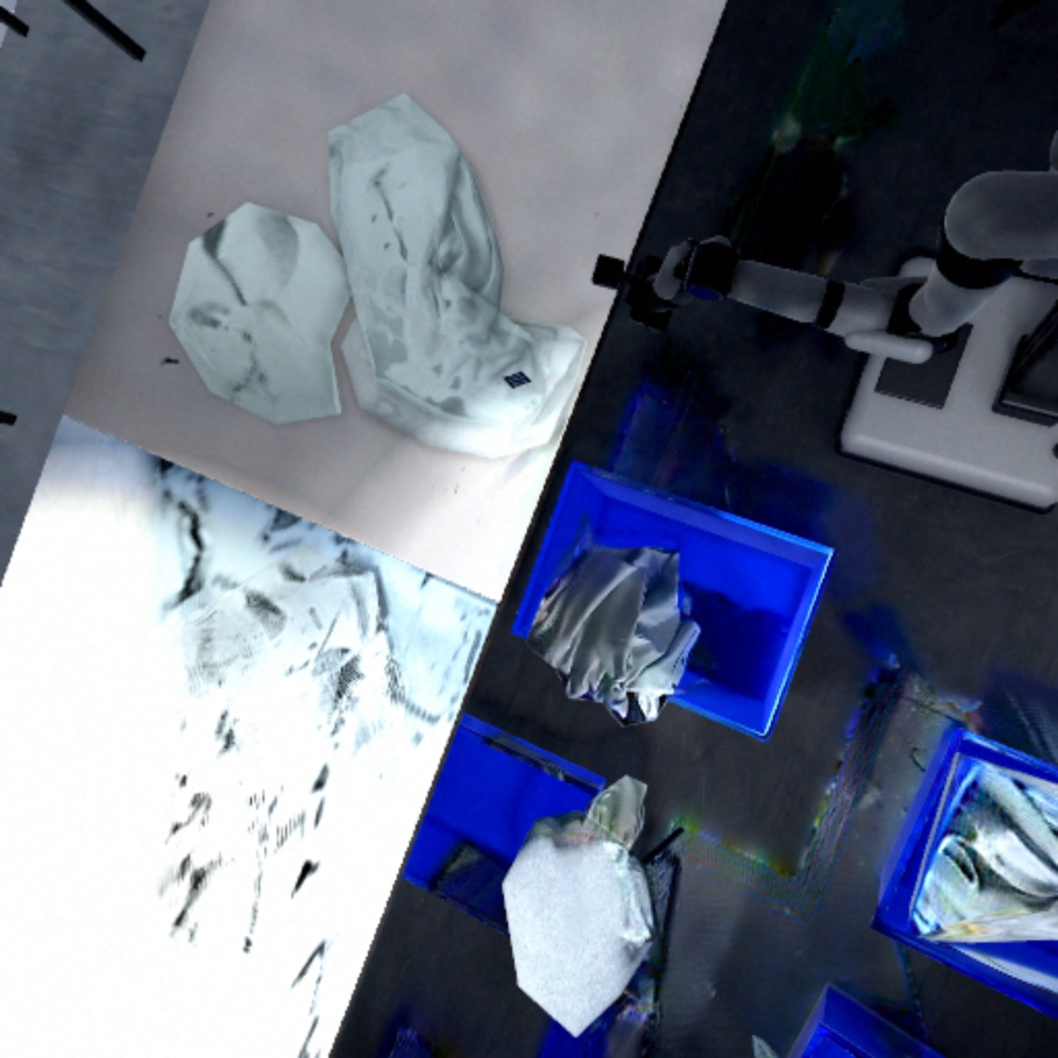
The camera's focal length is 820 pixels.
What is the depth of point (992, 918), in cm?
164.4
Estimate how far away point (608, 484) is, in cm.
202.7
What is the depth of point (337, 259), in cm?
172.3
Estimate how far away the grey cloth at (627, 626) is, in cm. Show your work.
True size ≈ 37.6 cm
Edges: (548, 587), (689, 657)
Size in the image = √((689 - 548)² + (657 - 587)²) = 157 px
Depth = focal length × true size / size in the image = 820 × 37.6 / 157 = 196.4 cm
